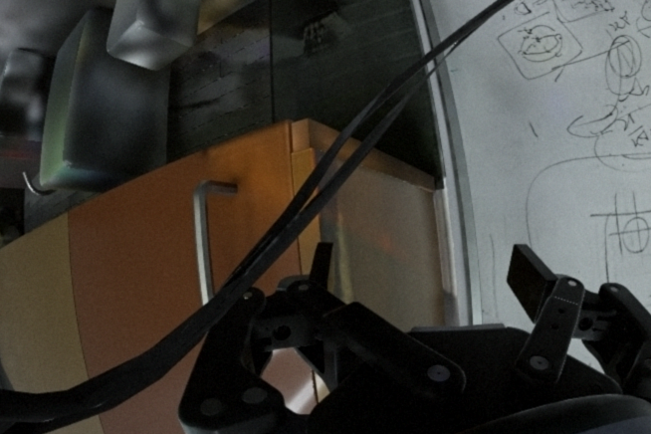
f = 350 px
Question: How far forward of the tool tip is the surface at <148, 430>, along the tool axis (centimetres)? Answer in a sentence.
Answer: In the gripper's forward direction, the gap from the tips to the surface at <148, 430> measures 4.8 centimetres.

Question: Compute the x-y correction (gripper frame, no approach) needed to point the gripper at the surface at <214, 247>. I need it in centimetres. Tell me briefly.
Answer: It's 14.3 centimetres to the left and 3.4 centimetres down.

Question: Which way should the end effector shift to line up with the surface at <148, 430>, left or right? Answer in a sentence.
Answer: Relative to my fingers, the surface at <148, 430> is on my left.

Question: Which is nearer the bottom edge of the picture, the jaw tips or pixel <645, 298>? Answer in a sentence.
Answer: Pixel <645, 298> is nearer the bottom of the picture than the jaw tips.

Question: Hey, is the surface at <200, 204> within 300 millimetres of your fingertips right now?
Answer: yes

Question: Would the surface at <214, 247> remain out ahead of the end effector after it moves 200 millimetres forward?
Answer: no

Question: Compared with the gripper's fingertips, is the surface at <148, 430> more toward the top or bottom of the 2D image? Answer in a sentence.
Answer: The surface at <148, 430> is closer to the bottom edge than the gripper's fingertips.

